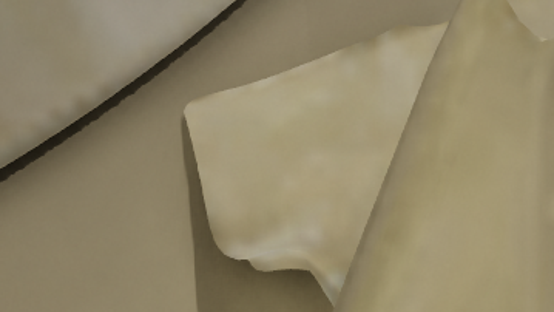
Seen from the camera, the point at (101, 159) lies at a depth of 24 cm.
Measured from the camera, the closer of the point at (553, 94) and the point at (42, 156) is the point at (553, 94).
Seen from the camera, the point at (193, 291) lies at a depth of 22 cm.
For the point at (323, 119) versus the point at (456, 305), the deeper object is the point at (323, 119).
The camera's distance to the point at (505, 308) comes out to 10 cm.
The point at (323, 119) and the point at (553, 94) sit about 13 cm from each other.
